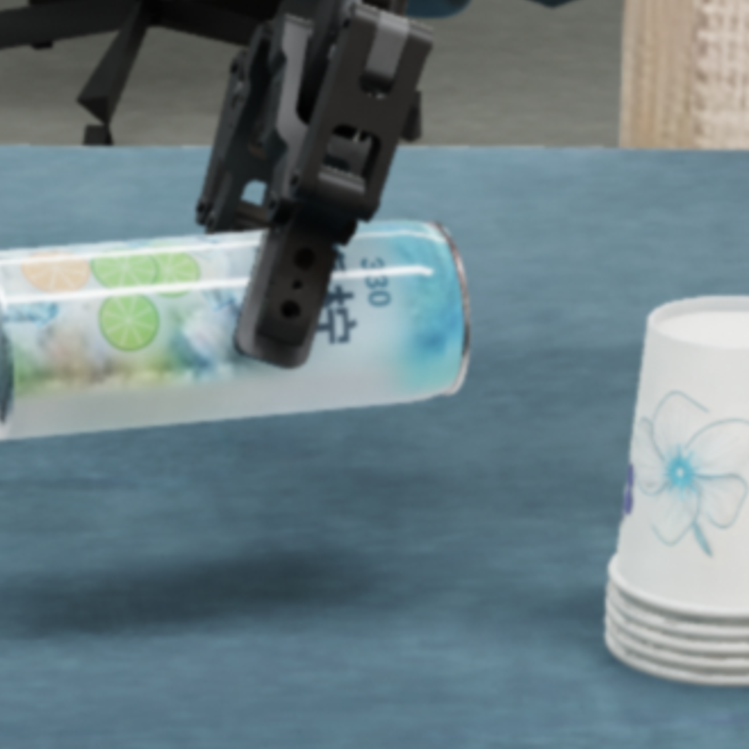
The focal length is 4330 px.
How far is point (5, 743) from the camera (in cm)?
123.4
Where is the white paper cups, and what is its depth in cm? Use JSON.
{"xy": [686, 622], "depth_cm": 128.9}
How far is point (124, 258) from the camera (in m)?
1.272
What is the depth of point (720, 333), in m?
1.293
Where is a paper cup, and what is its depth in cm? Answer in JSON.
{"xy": [613, 647], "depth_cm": 131.3}
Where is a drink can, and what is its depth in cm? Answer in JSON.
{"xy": [94, 340], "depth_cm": 125.9}
